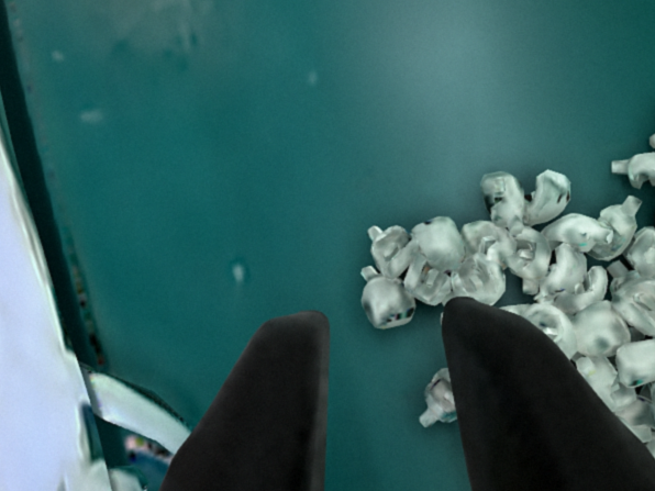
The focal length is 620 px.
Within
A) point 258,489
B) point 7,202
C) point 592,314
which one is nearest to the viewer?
point 258,489

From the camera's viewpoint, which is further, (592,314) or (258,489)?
(592,314)

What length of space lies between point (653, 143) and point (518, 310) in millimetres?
51

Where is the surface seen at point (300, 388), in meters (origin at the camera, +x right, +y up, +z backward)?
(-0.003, -0.016, -0.068)

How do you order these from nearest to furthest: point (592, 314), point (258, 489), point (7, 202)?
point (258, 489), point (592, 314), point (7, 202)

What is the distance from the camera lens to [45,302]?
0.155 metres

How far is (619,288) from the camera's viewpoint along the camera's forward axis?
0.136m

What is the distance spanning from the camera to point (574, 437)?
0.059 meters

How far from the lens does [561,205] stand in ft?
0.449

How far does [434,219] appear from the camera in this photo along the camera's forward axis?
0.480 feet

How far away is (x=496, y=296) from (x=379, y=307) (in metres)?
0.027

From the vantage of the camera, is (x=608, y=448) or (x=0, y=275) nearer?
(x=608, y=448)

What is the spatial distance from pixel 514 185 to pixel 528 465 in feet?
0.289

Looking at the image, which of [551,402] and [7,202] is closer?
[551,402]

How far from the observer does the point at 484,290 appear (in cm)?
14.1

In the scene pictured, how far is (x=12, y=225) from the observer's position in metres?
0.158

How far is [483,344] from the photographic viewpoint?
0.078m

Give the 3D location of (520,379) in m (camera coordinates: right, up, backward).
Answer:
(0.021, -0.015, -0.068)

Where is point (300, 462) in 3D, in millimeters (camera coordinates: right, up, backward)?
(-3, -21, -60)

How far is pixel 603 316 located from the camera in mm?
129

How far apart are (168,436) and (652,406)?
0.111m

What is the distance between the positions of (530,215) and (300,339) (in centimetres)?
8.1
